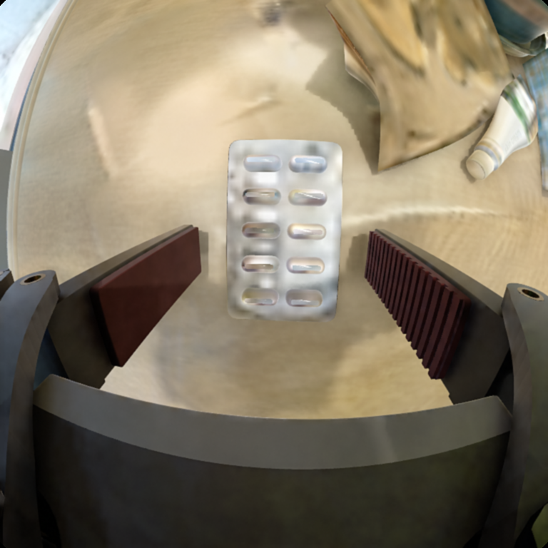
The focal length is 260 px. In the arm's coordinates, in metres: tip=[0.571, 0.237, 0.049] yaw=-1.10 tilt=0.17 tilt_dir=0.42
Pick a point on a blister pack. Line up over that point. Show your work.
Blister pack: pixel (285, 257)
Going straight down, the gripper lands at: (283, 244)
Offset right in the image: about 0.001 m
Offset up in the image: about -0.006 m
Image right, in the arm's axes = (cos(yaw), sin(yaw)) = (cos(-1.10), sin(-1.10)) = (0.454, -0.891)
Image up, in the arm's axes = (-sin(yaw), cos(yaw)) = (0.891, 0.454)
Move = offset right * image right + offset up * image up = 0.001 * (0.454, -0.891) + (-0.006) * (0.891, 0.454) = (-0.005, -0.004) m
Target = tip + move = (0.571, 0.237) + (-0.005, -0.004) = (0.566, 0.233) m
Distance to move = sqrt((-0.005)^2 + (-0.004)^2) = 0.006 m
Lined up already (within 0.02 m)? 0.006 < 0.02, so yes
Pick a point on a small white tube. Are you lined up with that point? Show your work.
Small white tube: pixel (514, 128)
Going straight down, the gripper lands at: (283, 244)
Offset right in the image: about 0.151 m
Offset up in the image: about 0.087 m
Image right, in the arm's axes = (cos(yaw), sin(yaw)) = (cos(-1.10), sin(-1.10)) = (0.454, -0.891)
Image up, in the arm's axes = (-sin(yaw), cos(yaw)) = (0.891, 0.454)
Move = offset right * image right + offset up * image up = 0.151 * (0.454, -0.891) + 0.087 * (0.891, 0.454) = (0.146, -0.095) m
Target = tip + move = (0.571, 0.237) + (0.146, -0.095) = (0.717, 0.142) m
Distance to move = sqrt(0.146^2 + (-0.095)^2) = 0.174 m
Lined up (within 0.02 m)? 0.174 >= 0.02, so no
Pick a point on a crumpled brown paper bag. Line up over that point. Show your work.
Crumpled brown paper bag: pixel (439, 68)
Going straight down, the gripper lands at: (283, 244)
Offset right in the image: about 0.085 m
Offset up in the image: about 0.106 m
Image right, in the arm's axes = (cos(yaw), sin(yaw)) = (cos(-1.10), sin(-1.10)) = (0.454, -0.891)
Image up, in the arm's axes = (-sin(yaw), cos(yaw)) = (0.891, 0.454)
Move = offset right * image right + offset up * image up = 0.085 * (0.454, -0.891) + 0.106 * (0.891, 0.454) = (0.133, -0.028) m
Target = tip + move = (0.571, 0.237) + (0.133, -0.028) = (0.704, 0.209) m
Distance to move = sqrt(0.133^2 + (-0.028)^2) = 0.136 m
Lined up already (within 0.02 m)? 0.136 >= 0.02, so no
